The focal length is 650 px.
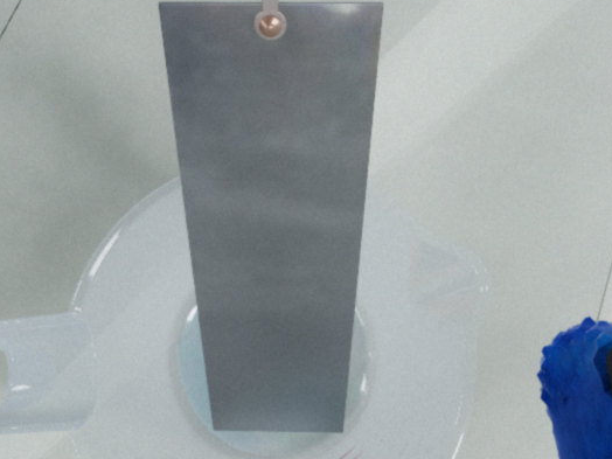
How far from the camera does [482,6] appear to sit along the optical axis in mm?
260

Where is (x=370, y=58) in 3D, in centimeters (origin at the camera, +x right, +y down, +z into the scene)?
(1.3, -3.5, 13.0)

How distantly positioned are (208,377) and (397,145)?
0.111m

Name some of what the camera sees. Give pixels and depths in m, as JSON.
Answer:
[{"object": "metal plate", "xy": [282, 133], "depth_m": 0.142}]

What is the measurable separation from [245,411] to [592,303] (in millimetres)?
129

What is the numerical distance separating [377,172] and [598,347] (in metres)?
0.176

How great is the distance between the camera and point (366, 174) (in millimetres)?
150

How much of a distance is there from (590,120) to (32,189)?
214 mm

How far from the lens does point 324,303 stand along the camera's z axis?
179 millimetres

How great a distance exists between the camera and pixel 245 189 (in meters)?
0.152

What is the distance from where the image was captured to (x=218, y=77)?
0.133 m

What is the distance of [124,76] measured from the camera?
0.818 ft

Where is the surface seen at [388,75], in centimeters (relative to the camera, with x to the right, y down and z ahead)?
(3.2, -6.1, 25.3)

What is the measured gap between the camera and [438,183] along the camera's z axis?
245 millimetres

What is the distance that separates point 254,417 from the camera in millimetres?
216
